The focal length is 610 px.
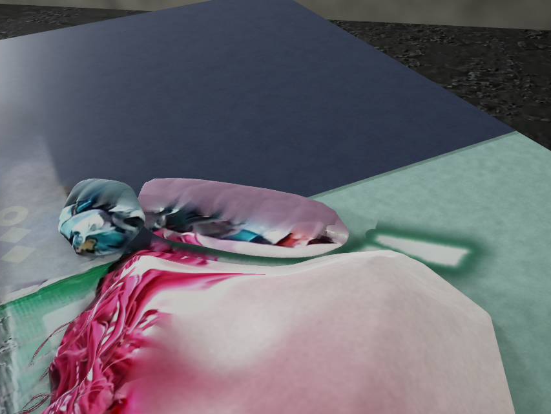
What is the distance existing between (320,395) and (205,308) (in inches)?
3.79

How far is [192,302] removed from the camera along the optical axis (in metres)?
0.38

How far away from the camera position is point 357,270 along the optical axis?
39.1 cm

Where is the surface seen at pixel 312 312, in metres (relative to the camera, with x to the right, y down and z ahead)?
(0.022, 0.063, 0.366)

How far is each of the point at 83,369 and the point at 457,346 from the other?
23.2 centimetres

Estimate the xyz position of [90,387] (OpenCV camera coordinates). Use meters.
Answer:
(-0.103, 0.101, 0.344)

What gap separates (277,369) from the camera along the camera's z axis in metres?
0.34

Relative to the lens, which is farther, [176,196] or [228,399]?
[176,196]

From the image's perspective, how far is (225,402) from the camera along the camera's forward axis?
1.056 ft

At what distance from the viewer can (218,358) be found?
35.0 centimetres

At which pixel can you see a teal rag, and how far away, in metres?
(115, 220), 0.507 metres

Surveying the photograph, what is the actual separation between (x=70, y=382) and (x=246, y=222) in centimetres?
19.0

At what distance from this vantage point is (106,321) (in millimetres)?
384

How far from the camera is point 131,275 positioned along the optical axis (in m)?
0.40

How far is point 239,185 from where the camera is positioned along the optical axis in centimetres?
56.6

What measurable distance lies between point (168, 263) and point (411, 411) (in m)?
0.18

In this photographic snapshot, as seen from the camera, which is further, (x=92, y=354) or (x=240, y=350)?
(x=92, y=354)

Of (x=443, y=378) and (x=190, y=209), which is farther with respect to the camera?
(x=190, y=209)
